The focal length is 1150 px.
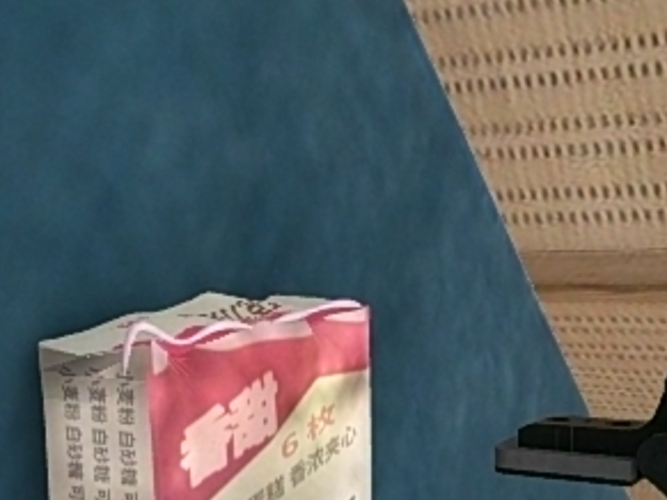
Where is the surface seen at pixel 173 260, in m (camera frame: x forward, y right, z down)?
(0.320, -0.045, 0.003)

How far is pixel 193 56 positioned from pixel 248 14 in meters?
0.032

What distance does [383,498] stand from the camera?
425 mm

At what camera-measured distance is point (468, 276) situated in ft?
1.612

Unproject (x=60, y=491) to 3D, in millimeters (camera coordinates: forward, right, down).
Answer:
(274, -67, 59)

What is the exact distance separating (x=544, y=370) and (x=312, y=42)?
249 mm

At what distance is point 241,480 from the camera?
11.42 inches

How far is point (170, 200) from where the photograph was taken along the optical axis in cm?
31.9

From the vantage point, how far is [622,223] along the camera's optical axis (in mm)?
1062

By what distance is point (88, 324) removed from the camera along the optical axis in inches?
11.39

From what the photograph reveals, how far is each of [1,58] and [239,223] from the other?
101 millimetres

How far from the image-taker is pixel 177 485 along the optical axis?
0.267 meters

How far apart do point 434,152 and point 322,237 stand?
0.093 meters

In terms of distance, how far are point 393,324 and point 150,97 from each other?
0.156m

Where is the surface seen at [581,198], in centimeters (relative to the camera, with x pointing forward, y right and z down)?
(107.2, 22.4, -4.6)

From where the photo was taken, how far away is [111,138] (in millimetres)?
298

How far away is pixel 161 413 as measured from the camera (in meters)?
0.263
